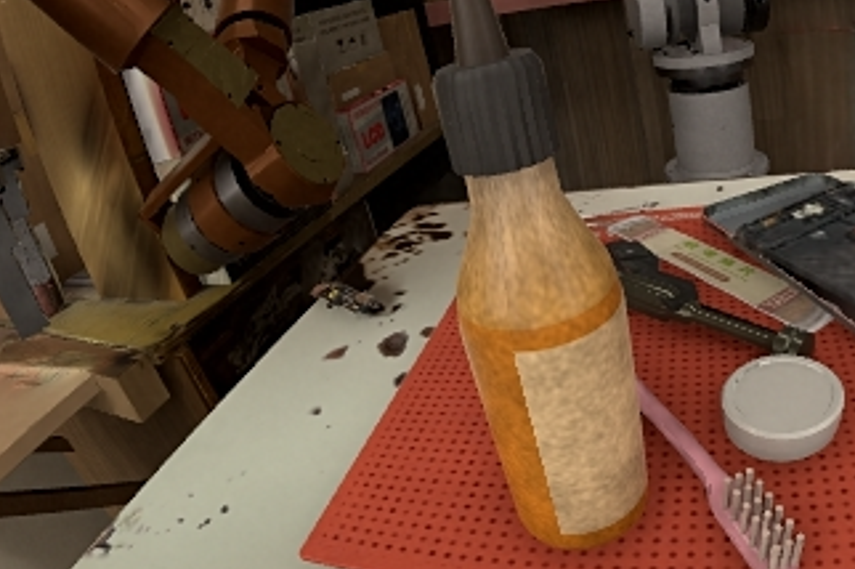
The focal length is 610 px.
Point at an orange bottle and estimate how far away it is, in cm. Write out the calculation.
Pixel: (545, 336)
Edge pixels: (459, 317), (620, 284)
Size in pixels = sqrt((620 - 459)^2 + (317 - 284)^2) = 164 px
Actual size ≈ 2.9 cm
Depth = focal length * actual size / size in pixels = 610 * 2.9 / 164 = 10.8 cm
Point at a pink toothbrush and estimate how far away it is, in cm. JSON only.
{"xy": [779, 565], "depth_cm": 10.2}
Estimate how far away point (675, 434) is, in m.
0.145
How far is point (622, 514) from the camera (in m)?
0.121
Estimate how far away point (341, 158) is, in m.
0.368
